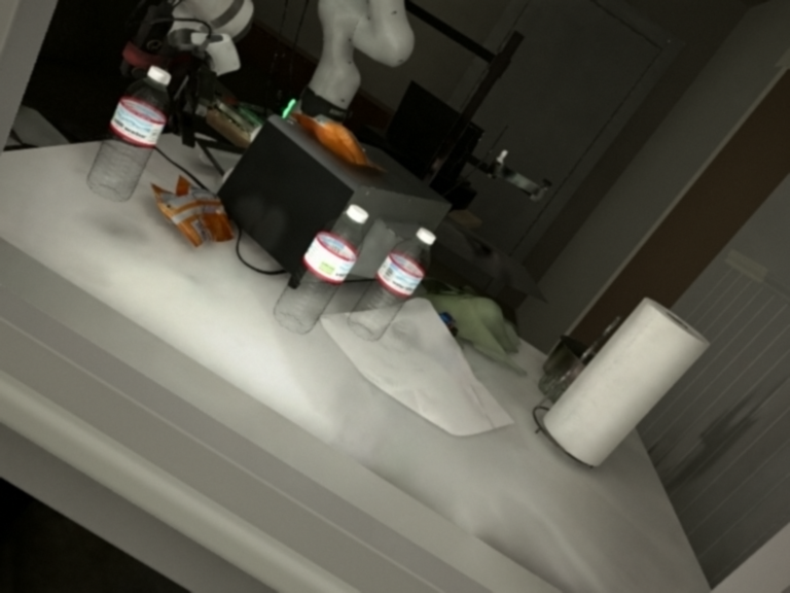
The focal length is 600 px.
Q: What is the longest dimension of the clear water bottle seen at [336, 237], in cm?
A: 18.0
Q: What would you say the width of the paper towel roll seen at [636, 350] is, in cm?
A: 11.8
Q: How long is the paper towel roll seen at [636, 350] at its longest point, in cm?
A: 28.4
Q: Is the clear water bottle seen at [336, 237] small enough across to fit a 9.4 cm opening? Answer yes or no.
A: Yes
